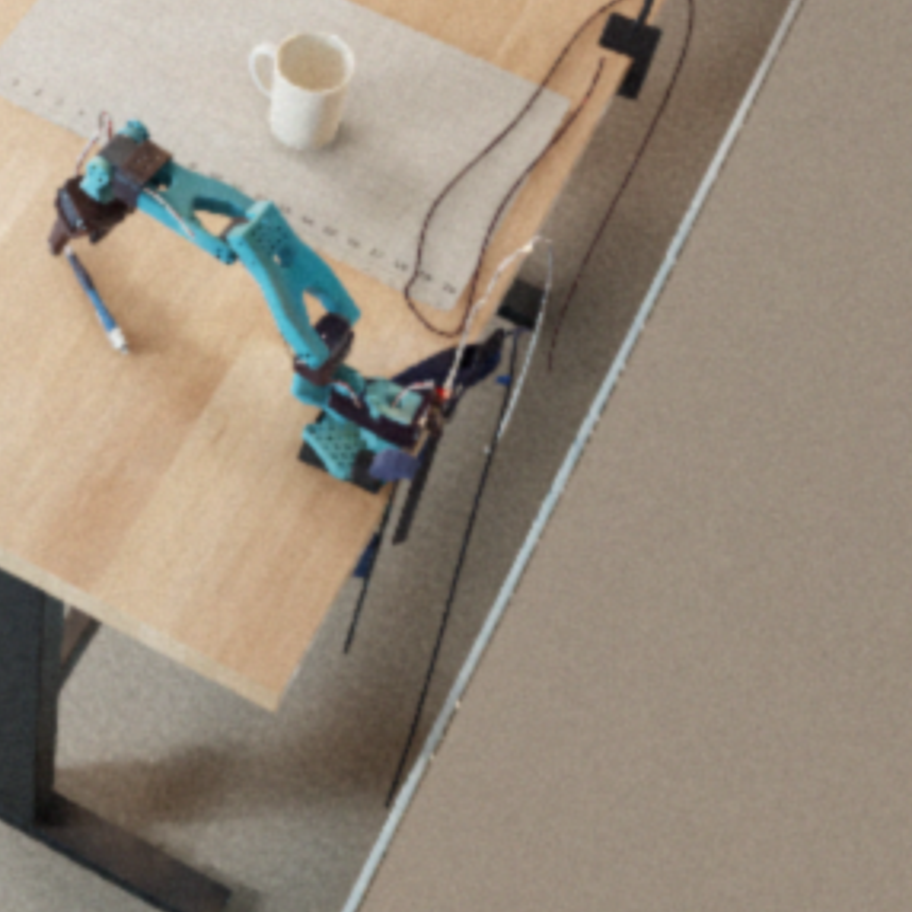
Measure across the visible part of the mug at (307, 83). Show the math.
Physical size ~ 11.1 cm
Opposite edges: (294, 35), (323, 143)
Apparent size = sqrt((323 - 294)**2 + (143 - 35)**2) = 112 px
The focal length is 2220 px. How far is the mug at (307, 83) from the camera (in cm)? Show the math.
Depth = focal length * physical size / apparent size = 2220 * 11.1 / 112 = 220.0 cm
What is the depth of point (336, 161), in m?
2.206
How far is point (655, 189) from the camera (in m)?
3.345
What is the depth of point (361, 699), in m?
2.835
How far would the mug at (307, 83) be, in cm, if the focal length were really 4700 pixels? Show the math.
Depth = focal length * physical size / apparent size = 4700 * 11.1 / 112 = 465.8 cm
